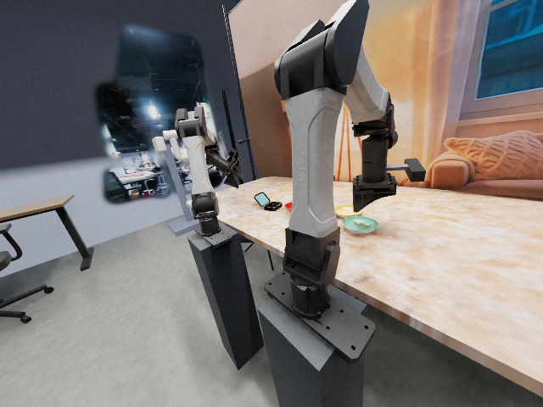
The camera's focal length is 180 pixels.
Seen from the camera, the pill box seen at (261, 200) lies at a depth of 85.1 centimeters.
Seen from the camera, the green round dish seen at (350, 226) lies at a depth of 57.5 centimeters.
Seen from the camera, the point at (211, 242) lies at a depth of 59.6 centimeters.
Seen from the camera, the point at (373, 115) lies at a depth of 37.4 centimeters.
Seen from the camera, the point at (198, 108) lies at a depth of 65.8 centimeters.
